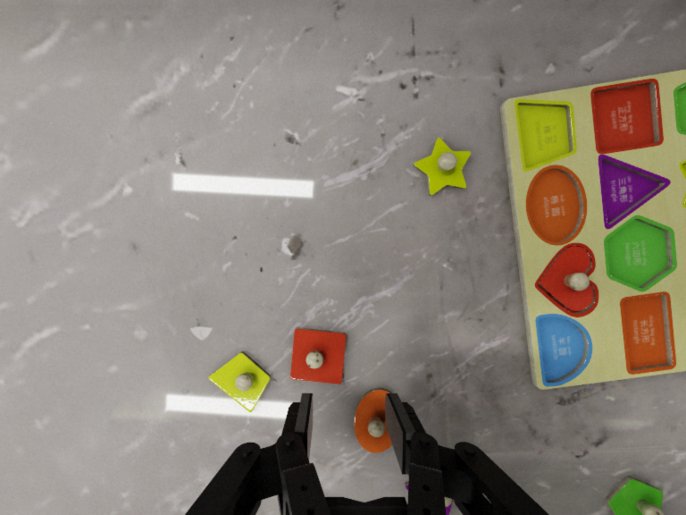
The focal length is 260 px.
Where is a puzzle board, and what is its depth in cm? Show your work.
Location: (660, 215)
Endpoints: (626, 78), (661, 374)
Apparent size = sqrt((661 - 626)^2 + (374 - 78)^2) = 298 px
Actual size: about 22.7 cm
Depth = focal length * actual size / apparent size = 260 * 22.7 / 298 = 19.8 cm
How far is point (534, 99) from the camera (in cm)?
19.5
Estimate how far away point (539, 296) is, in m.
0.202
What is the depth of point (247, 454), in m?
0.116
